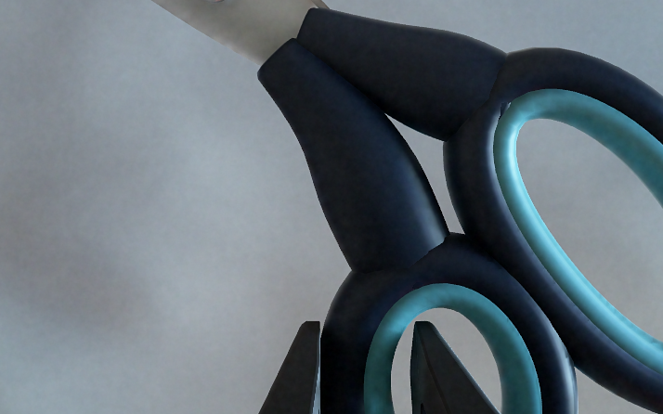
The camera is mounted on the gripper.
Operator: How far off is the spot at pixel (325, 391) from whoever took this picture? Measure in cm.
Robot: That's 13.0 centimetres.
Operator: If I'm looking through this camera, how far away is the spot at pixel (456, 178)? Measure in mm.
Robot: I'd estimate 127 millimetres.
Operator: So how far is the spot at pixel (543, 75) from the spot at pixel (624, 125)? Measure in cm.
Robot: roughly 1.7 centimetres
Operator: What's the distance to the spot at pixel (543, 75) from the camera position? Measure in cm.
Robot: Looks like 12.2 centimetres.
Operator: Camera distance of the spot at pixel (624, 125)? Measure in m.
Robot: 0.124 metres.
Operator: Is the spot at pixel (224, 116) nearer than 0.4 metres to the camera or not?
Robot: yep
